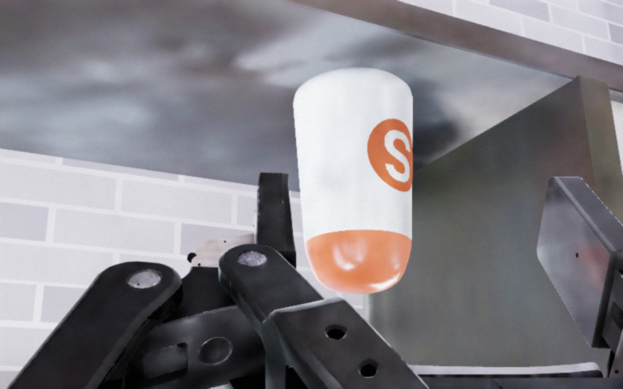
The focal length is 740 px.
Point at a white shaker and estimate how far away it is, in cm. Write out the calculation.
Pixel: (347, 150)
Opposite edges: (352, 67), (352, 294)
Size in the image = 294 - 67 = 227 px
True size ≈ 6.1 cm
Depth = focal length * true size / size in the image = 740 * 6.1 / 227 = 19.9 cm
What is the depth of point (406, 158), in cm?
20.0
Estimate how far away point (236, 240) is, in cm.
14.3
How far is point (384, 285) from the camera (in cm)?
19.5
